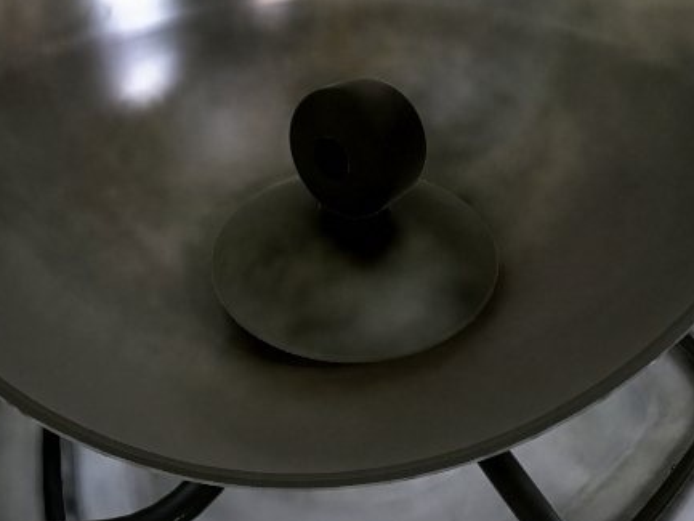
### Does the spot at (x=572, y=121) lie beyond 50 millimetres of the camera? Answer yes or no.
yes

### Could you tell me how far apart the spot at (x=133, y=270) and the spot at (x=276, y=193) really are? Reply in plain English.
Close to 45 millimetres.

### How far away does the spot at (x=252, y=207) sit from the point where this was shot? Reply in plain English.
About 100 millimetres from the camera.

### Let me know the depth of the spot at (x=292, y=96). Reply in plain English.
The camera is 138 millimetres from the spot at (x=292, y=96).

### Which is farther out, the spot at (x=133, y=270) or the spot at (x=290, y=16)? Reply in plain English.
My answer is the spot at (x=290, y=16).

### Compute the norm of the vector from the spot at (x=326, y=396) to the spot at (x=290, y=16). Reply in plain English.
Somewhere around 137 millimetres.

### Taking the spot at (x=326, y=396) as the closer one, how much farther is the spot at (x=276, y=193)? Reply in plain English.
About 40 millimetres further away.

